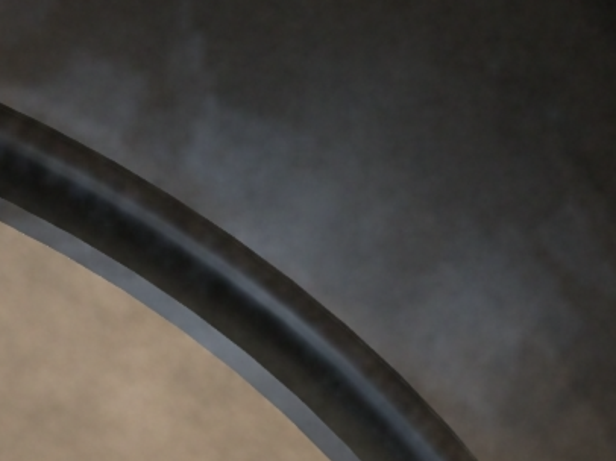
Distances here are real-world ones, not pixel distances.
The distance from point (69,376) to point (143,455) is 9.4 centimeters.
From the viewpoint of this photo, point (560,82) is 9.8 centimeters away.
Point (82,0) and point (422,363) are 4.0 centimeters apart.
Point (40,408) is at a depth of 105.4 centimeters.
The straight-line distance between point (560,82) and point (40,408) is 99.6 centimeters.
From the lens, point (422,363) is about 10.4 centimeters away.
